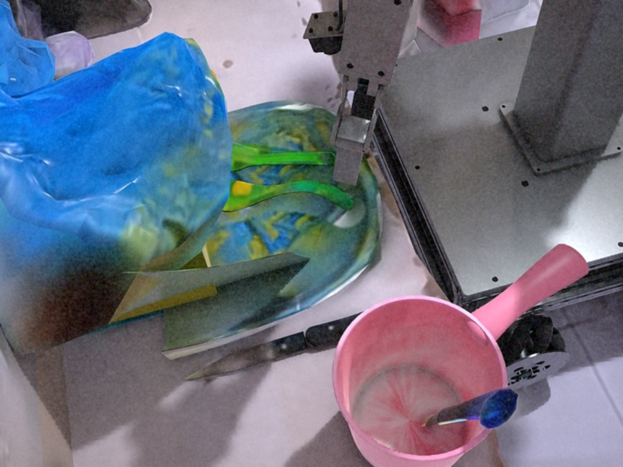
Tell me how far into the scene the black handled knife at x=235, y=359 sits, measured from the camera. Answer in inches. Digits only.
30.2
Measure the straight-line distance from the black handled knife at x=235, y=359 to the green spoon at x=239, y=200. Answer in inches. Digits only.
7.6
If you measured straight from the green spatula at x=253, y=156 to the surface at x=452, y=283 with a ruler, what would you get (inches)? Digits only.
21.2
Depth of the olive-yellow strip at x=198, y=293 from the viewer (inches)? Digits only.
30.9
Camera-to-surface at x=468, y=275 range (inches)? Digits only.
49.2
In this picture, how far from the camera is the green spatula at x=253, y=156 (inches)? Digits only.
34.8
